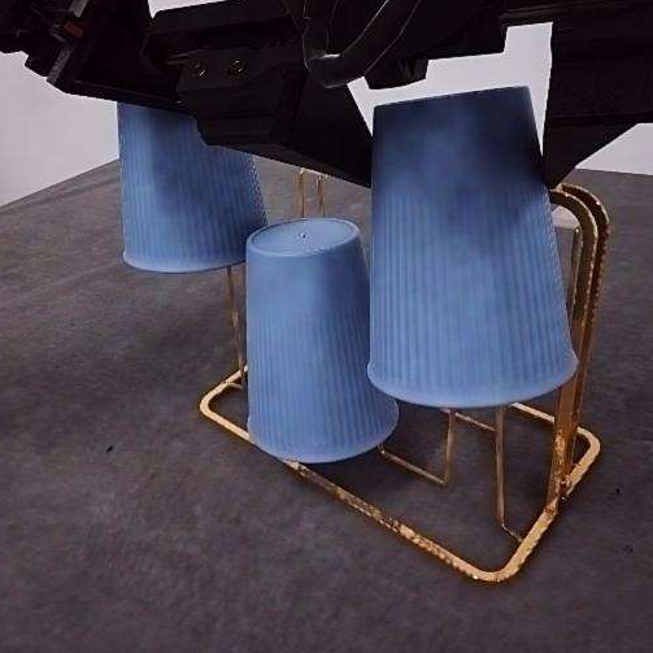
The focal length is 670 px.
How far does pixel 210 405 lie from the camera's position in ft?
1.497

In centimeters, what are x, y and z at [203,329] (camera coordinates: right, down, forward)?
(-10.0, 0.2, 54.5)

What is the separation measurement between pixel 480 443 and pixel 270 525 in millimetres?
135

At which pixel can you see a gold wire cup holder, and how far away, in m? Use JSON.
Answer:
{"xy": [586, 208], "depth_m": 0.267}

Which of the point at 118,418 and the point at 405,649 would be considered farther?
the point at 118,418

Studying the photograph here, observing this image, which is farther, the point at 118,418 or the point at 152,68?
the point at 118,418

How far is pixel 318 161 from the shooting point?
23.0 cm

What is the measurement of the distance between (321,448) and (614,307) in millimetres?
307

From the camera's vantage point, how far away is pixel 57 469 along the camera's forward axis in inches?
16.25

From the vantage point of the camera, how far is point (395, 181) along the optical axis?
0.770ft

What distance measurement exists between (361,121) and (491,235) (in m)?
0.069

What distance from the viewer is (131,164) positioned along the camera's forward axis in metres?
0.334

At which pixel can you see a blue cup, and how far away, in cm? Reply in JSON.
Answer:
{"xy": [453, 256], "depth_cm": 22.9}

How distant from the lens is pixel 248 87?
0.651ft

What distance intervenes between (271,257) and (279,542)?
151 mm

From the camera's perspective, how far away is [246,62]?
198mm

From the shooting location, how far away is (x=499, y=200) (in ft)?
0.740

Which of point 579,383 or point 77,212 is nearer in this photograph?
point 579,383

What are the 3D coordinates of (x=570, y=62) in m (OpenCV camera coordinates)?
(0.064, -0.069, 0.174)
